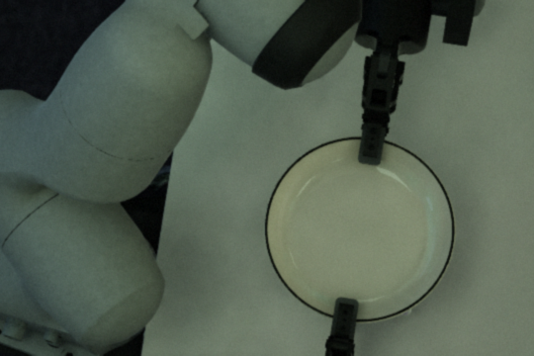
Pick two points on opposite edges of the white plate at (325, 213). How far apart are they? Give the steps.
Physical span ≈ 18.4 cm
Edges: (264, 218), (454, 241)
Span in the image = √((454 − 264)² + (241 − 218)²) = 191 px
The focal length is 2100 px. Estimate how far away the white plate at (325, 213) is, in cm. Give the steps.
Distance from the camera = focal length × physical span / span in the image = 2100 × 18.4 / 191 = 202.3 cm
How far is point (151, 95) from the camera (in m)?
1.632
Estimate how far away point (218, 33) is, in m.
1.651
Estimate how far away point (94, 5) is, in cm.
305.3
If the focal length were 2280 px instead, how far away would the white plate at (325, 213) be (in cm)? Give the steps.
Distance from the camera = focal length × physical span / span in the image = 2280 × 18.4 / 191 = 219.6 cm
